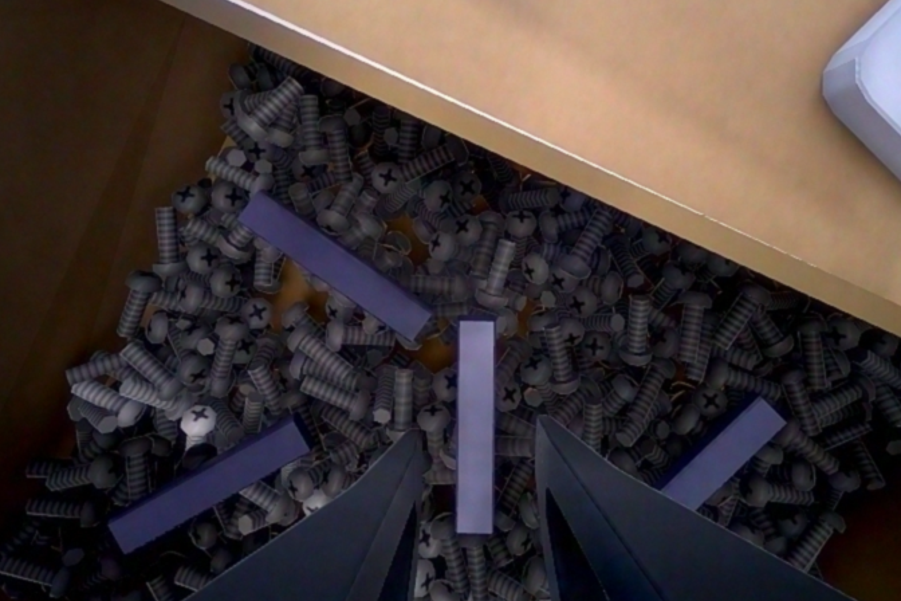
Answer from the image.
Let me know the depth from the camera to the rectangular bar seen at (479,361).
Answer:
128 mm
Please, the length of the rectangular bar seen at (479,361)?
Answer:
51 mm
